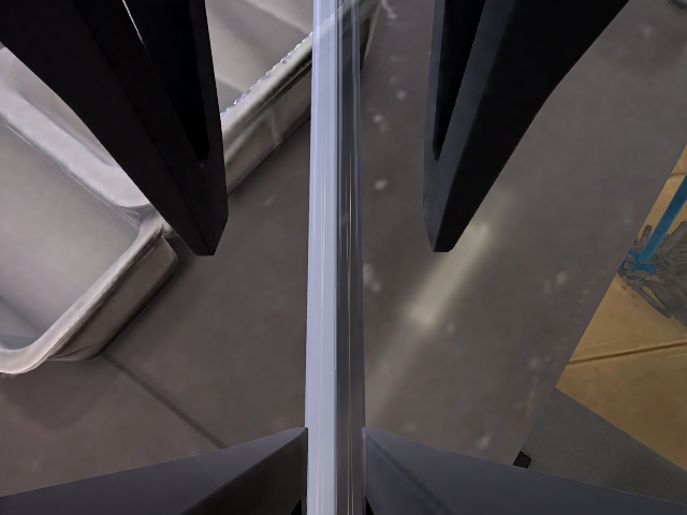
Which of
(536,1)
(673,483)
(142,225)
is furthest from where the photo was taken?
(673,483)

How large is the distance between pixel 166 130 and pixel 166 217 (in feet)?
0.05

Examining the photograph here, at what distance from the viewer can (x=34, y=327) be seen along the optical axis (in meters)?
0.22

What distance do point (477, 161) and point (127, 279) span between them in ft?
0.57

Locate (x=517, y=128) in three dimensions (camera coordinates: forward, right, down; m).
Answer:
(0.056, 0.021, -0.016)

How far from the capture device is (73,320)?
176 mm

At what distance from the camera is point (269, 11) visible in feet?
0.83

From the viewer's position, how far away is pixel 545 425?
0.79 meters

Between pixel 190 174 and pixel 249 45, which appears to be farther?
pixel 249 45

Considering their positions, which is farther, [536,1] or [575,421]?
[575,421]

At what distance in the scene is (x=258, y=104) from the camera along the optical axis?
19.9cm

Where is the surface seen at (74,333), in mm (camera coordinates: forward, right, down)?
(188, -109, 31)

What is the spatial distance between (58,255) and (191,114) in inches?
7.75

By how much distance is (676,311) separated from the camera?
102.3 centimetres

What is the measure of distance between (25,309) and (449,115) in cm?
23.2

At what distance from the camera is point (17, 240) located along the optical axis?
0.24 m

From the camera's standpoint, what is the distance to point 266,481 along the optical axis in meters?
0.05
